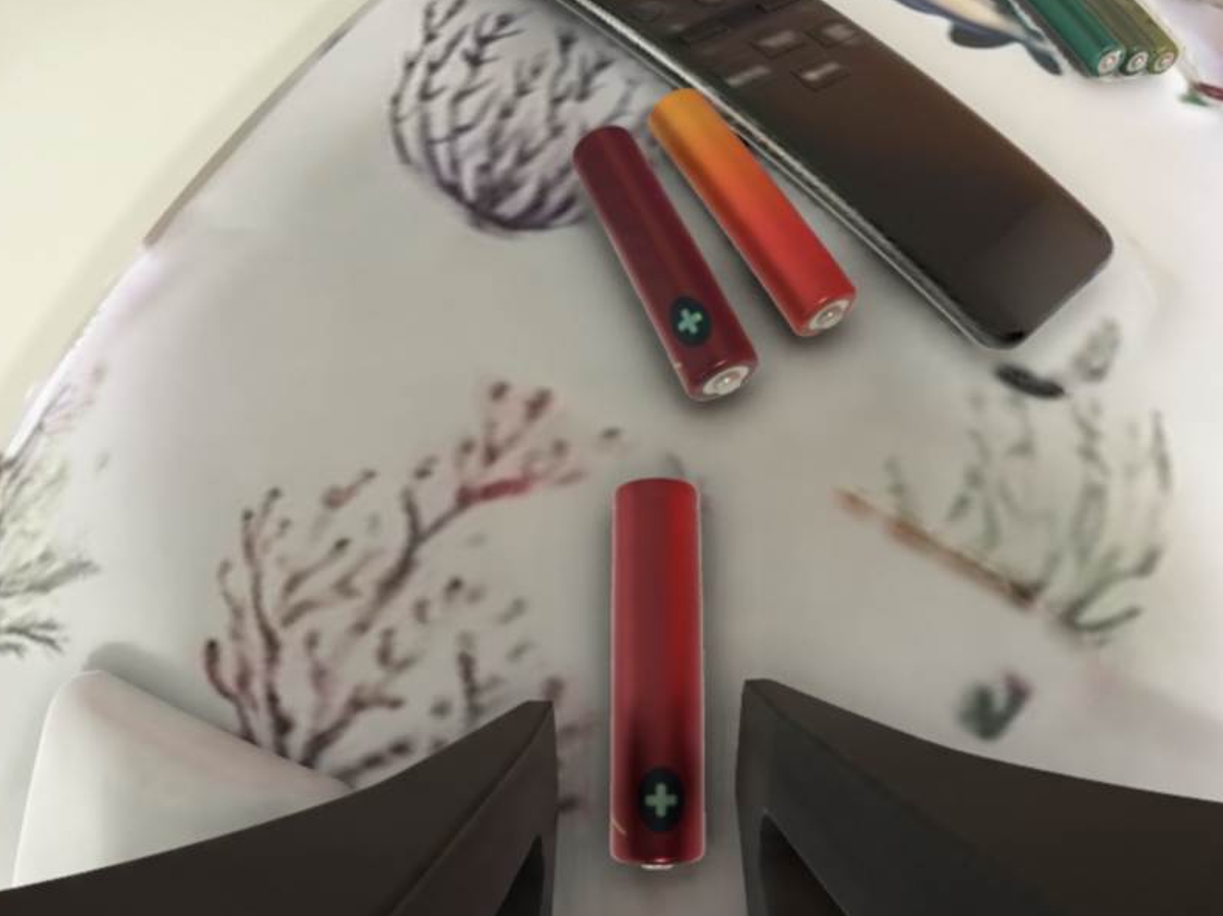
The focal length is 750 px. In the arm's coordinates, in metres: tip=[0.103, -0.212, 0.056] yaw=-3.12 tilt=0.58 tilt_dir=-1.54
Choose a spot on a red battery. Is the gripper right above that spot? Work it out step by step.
Red battery: at (646, 506)
Going straight down, the gripper lands at: (645, 743)
Gap right in the image ≈ 0.000 m
Gap up in the image ≈ 0.026 m
Image right, in the arm's axes = (cos(yaw), sin(yaw)) = (cos(-3.12), sin(-3.12)) = (-1.000, -0.022)
Image up, in the arm's axes = (-sin(yaw), cos(yaw)) = (0.022, -1.000)
Move = gap right × image right + gap up × image up = 0.000 × (-1.000, -0.022) + 0.026 × (0.022, -1.000) = (0.001, -0.026) m
Target = tip + move = (0.103, -0.212) + (0.001, -0.026) = (0.104, -0.238) m
Length of the move = √(0.001² + (-0.026)²) = 0.026 m
Lined up (within 0.02 m)? 0.026 ≥ 0.02, so no
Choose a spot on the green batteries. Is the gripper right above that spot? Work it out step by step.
Green batteries: at (1123, 45)
Going straight down, the gripper lands at: (645, 743)
Gap right in the image ≈ 0.101 m
Gap up in the image ≈ 0.119 m
Image right, in the arm's axes = (cos(yaw), sin(yaw)) = (cos(-3.12), sin(-3.12)) = (-1.000, -0.022)
Image up, in the arm's axes = (-sin(yaw), cos(yaw)) = (0.022, -1.000)
Move = gap right × image right + gap up × image up = 0.101 × (-1.000, -0.022) + 0.119 × (0.022, -1.000) = (-0.098, -0.121) m
Target = tip + move = (0.103, -0.212) + (-0.098, -0.121) = (0.005, -0.333) m
Length of the move = √((-0.098)² + (-0.121)²) = 0.156 m
Lined up (within 0.02 m)? 0.156 ≥ 0.02, so no
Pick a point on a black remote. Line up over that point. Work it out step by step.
Black remote: at (869, 98)
Going straight down, the gripper lands at: (645, 743)
Gap right in the image ≈ 0.037 m
Gap up in the image ≈ 0.093 m
Image right, in the arm's axes = (cos(yaw), sin(yaw)) = (cos(-3.12), sin(-3.12)) = (-1.000, -0.022)
Image up, in the arm's axes = (-sin(yaw), cos(yaw)) = (0.022, -1.000)
Move = gap right × image right + gap up × image up = 0.037 × (-1.000, -0.022) + 0.093 × (0.022, -1.000) = (-0.035, -0.094) m
Target = tip + move = (0.103, -0.212) + (-0.035, -0.094) = (0.068, -0.306) m
Length of the move = √((-0.035)² + (-0.094)²) = 0.100 m
Lined up already (within 0.02 m)? 0.100 ≥ 0.02, so no
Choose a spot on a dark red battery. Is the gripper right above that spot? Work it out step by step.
Dark red battery: at (618, 195)
Going straight down, the gripper lands at: (645, 743)
Gap right in the image ≈ -0.003 m
Gap up in the image ≈ 0.070 m
Image right, in the arm's axes = (cos(yaw), sin(yaw)) = (cos(-3.12), sin(-3.12)) = (-1.000, -0.022)
Image up, in the arm's axes = (-sin(yaw), cos(yaw)) = (0.022, -1.000)
Move = gap right × image right + gap up × image up = -0.003 × (-1.000, -0.022) + 0.070 × (0.022, -1.000) = (0.005, -0.070) m
Target = tip + move = (0.103, -0.212) + (0.005, -0.070) = (0.108, -0.282) m
Length of the move = √(0.005² + (-0.070)²) = 0.070 m
Lined up (within 0.02 m)? 0.070 ≥ 0.02, so no
